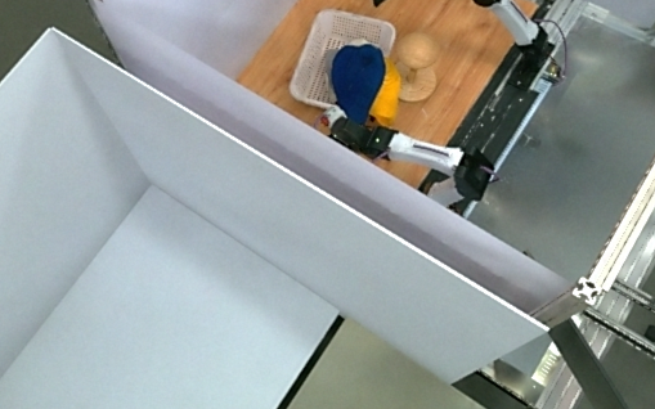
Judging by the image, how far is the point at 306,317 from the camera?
6.801ft

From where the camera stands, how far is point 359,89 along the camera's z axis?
6.935 ft

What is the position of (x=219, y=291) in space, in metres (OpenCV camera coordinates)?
(-0.329, 0.264, 2.093)

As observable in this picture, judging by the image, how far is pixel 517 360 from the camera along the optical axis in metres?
2.042

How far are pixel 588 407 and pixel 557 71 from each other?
4.063 ft

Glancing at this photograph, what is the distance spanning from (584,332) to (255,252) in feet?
3.066

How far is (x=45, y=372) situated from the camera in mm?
2006

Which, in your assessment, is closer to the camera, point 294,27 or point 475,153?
point 475,153

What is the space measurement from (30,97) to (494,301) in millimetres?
998

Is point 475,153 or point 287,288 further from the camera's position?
point 287,288

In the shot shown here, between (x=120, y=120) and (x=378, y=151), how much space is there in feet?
2.204

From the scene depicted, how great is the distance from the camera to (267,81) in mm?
2328

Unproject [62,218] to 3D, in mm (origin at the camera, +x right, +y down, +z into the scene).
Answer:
(-720, 41, 1802)

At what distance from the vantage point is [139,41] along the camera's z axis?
4.612 ft

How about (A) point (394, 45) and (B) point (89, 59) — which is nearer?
(B) point (89, 59)

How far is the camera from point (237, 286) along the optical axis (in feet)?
6.887

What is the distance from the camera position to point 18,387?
1.990 meters
